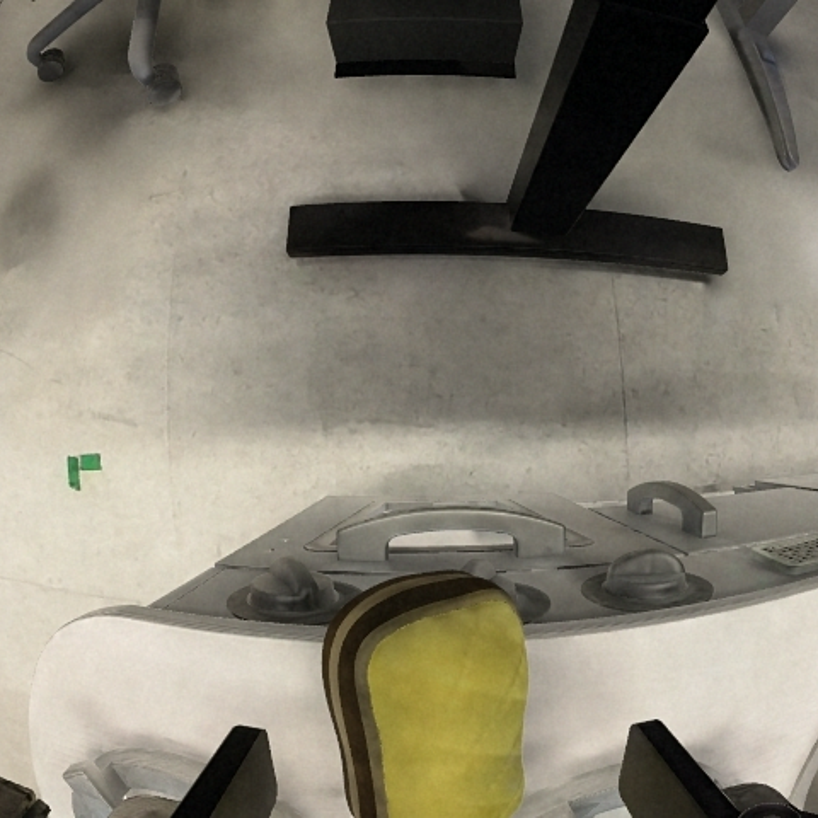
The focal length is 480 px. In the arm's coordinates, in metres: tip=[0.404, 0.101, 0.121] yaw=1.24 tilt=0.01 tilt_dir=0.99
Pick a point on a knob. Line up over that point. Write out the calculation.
Knob: pixel (650, 583)
Where the gripper would land: (439, 664)
Gap right in the picture ≈ 0.085 m
Gap up in the picture ≈ 0.012 m
Picture right, in the arm's axes = (cos(yaw), sin(yaw)) = (cos(1.24), sin(1.24)) = (0.325, 0.946)
Picture up, in the arm's axes = (-sin(yaw), cos(yaw)) = (-0.946, 0.325)
Move = gap right * picture right + gap up * picture up = 0.085 * (0.325, 0.946) + 0.012 * (-0.946, 0.325) = (0.016, 0.084) m
Goal = tip + move = (0.404, 0.101) + (0.016, 0.084) = (0.420, 0.185) m
Distance to move = sqrt(0.016^2 + 0.084^2) = 0.086 m
Lined up before the move (within 0.02 m)? 0.086 >= 0.02, so no
